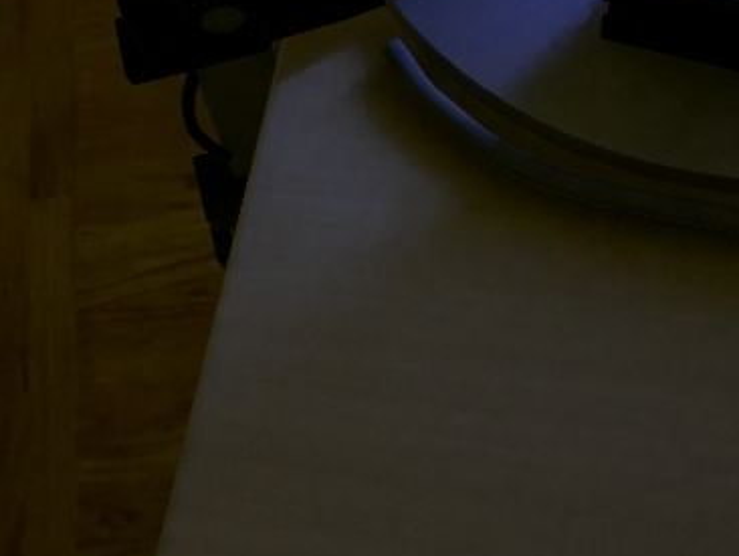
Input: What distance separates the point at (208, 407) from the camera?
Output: 22.5 centimeters
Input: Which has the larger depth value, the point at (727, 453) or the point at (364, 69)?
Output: the point at (364, 69)
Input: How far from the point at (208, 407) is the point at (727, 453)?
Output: 9.2 centimeters
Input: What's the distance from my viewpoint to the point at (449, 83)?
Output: 24.7 centimeters
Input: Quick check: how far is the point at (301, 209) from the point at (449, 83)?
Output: 3.9 centimeters
